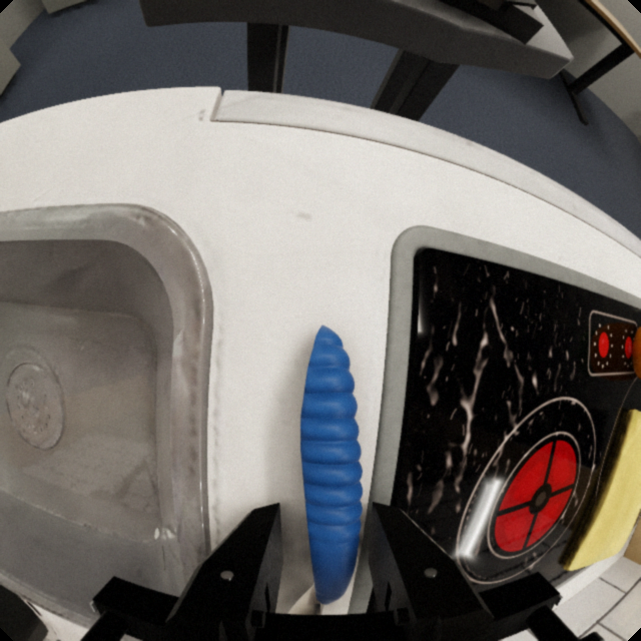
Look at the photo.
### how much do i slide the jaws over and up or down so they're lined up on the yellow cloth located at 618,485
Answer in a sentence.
Shift it 17.9 cm right and 3.1 cm down.

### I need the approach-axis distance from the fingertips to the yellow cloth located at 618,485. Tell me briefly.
Close to 2.4 cm.

